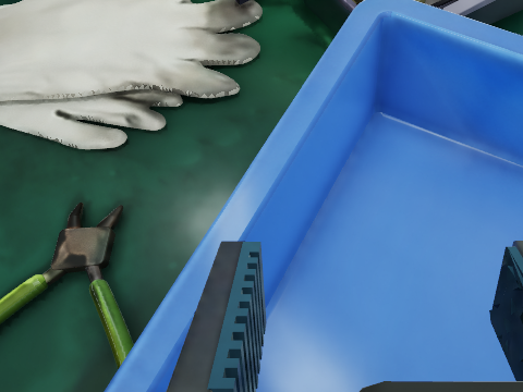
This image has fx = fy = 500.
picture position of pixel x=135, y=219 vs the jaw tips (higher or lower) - Higher
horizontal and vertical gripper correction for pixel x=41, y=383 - Left by 0.15 m, down by 0.12 m
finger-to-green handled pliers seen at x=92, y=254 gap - 0.20 m
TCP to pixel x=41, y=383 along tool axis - 0.08 m
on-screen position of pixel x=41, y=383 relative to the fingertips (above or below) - Below
